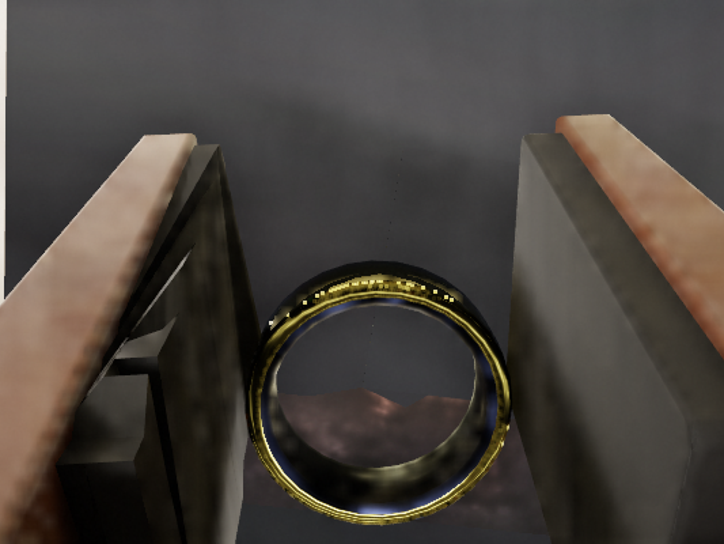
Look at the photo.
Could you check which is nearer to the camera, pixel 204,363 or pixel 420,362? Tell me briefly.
It looks like pixel 204,363 is nearer.

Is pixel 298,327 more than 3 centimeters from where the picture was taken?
Yes

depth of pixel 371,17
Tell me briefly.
About 8.8 centimeters from the camera.

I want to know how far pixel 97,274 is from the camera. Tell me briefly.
4.3 centimeters from the camera.

